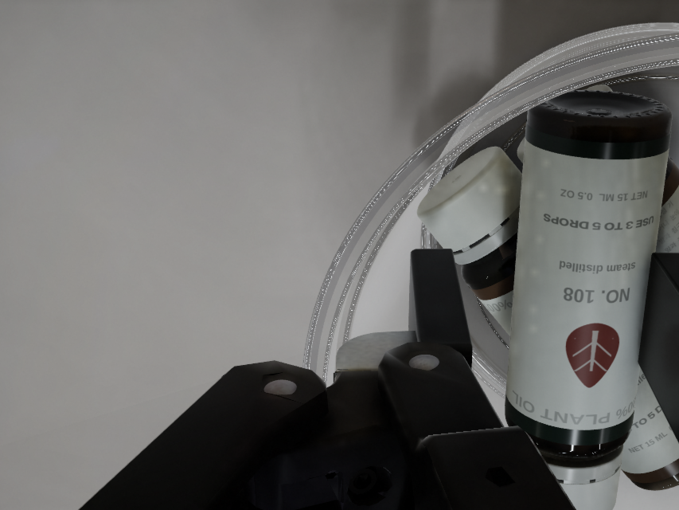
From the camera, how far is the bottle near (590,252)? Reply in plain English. Roughly 15.8 centimeters.
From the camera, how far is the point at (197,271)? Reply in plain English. Roughly 23.0 centimeters.
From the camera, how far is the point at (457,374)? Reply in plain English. Roughly 12.0 centimeters.
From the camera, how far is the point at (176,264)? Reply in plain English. Roughly 23.1 centimeters.
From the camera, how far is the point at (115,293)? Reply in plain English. Roughly 23.7 centimeters.
